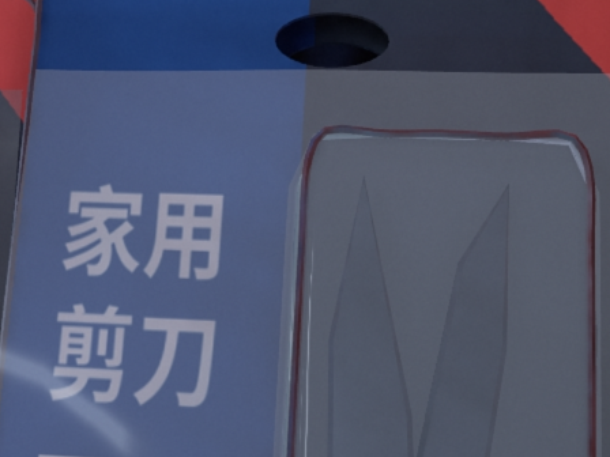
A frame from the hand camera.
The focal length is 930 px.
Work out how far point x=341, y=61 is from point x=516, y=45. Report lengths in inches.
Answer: 1.5
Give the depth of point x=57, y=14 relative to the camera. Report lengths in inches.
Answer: 5.9
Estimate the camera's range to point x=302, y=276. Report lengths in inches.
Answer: 5.0
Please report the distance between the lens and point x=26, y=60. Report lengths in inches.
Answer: 6.4
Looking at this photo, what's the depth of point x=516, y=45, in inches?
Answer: 5.6
